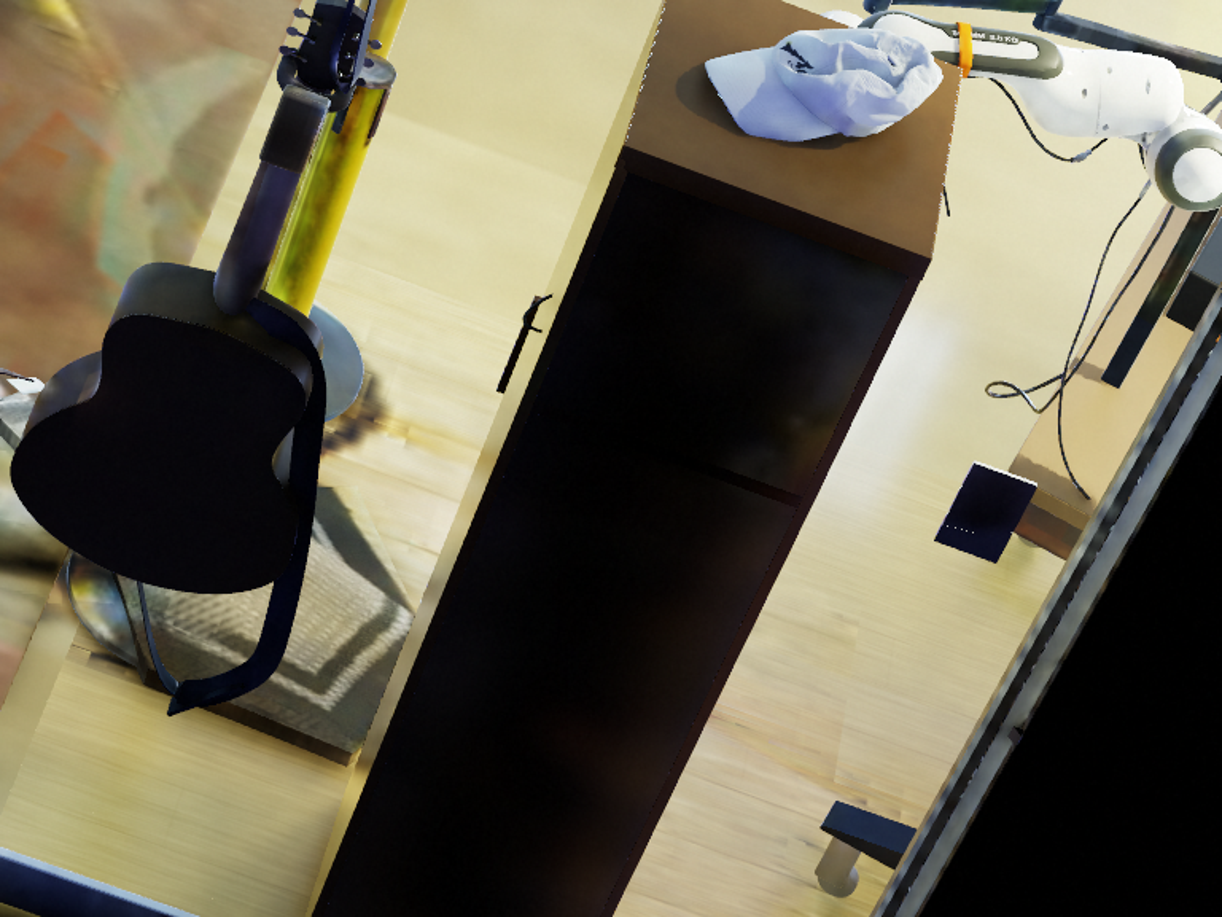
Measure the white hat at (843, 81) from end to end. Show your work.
Real size ≈ 26.6 cm
Edge pixels: (717, 91), (941, 75)
Size in pixels = √((941 - 717)² + (91 - 75)²) = 225 px
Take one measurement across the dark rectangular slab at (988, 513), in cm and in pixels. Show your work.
Real size ≈ 8.0 cm
Edge pixels: (954, 496), (1015, 527)
Size in pixels = √((1015 - 954)² + (527 - 496)²) = 68 px
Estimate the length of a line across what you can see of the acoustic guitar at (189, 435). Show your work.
Real size ≈ 36.4 cm
Edge pixels: (29, 417), (321, 450)
Size in pixels = √((321 - 29)² + (450 - 417)²) = 294 px
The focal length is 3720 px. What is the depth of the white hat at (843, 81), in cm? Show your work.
Distance from the camera = focal length · real size / size in pixels = 3720 · 26.6 / 225 = 439.8 cm
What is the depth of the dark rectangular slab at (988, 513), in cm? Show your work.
Distance from the camera = focal length · real size / size in pixels = 3720 · 8.0 / 68 = 437.6 cm
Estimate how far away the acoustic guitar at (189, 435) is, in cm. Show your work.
Distance from the camera = focal length · real size / size in pixels = 3720 · 36.4 / 294 = 460.6 cm
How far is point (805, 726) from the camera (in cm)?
574.8
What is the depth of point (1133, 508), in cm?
427.1
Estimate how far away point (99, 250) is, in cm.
603.3
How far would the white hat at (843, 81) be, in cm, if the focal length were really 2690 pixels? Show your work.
Distance from the camera = focal length · real size / size in pixels = 2690 · 26.6 / 225 = 318.0 cm
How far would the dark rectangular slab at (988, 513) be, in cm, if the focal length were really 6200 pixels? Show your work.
Distance from the camera = focal length · real size / size in pixels = 6200 · 8.0 / 68 = 729.4 cm
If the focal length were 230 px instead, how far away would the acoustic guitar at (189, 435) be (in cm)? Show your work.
Distance from the camera = focal length · real size / size in pixels = 230 · 36.4 / 294 = 28.5 cm
